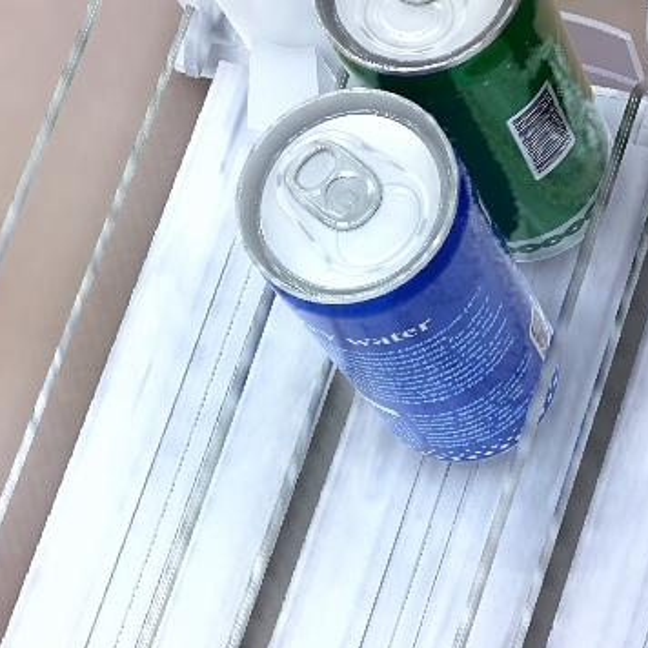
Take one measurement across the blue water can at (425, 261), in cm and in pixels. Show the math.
Physical size ~ 5.0 cm
Opposite edges: (313, 337), (491, 218)
Size in the image = sqrt((491 - 313)**2 + (337 - 218)**2) = 214 px
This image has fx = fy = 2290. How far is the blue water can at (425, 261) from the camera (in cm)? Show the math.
Depth = focal length * physical size / size in the image = 2290 * 5.0 / 214 = 53.5 cm
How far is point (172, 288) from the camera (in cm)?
66.5
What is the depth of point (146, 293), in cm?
66.7
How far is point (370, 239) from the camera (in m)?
0.509
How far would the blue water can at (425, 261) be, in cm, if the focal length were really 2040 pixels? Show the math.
Depth = focal length * physical size / size in the image = 2040 * 5.0 / 214 = 47.7 cm
